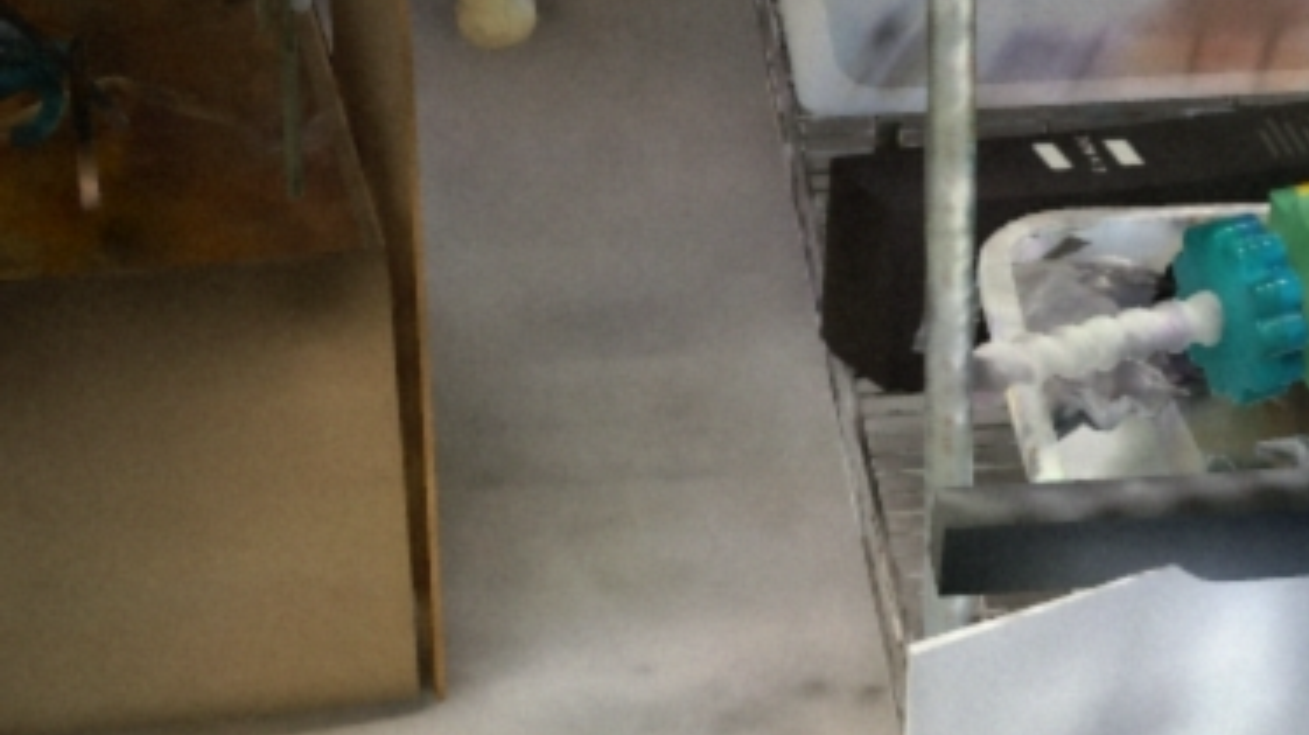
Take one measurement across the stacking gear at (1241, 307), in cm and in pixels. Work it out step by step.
Real span ≈ 10.0 cm
Endpoints: (1218, 221), (1266, 398)
Apparent span = √((1266 - 1218)² + (398 - 221)²) = 183 px
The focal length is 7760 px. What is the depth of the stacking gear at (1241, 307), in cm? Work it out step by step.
Distance = focal length · real span / apparent span = 7760 · 10.0 / 183 = 424.0 cm
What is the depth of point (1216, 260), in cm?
413.8
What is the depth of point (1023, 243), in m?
4.298
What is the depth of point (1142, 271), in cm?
432.2
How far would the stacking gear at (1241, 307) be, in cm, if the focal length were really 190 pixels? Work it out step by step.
Distance = focal length · real span / apparent span = 190 · 10.0 / 183 = 10.4 cm
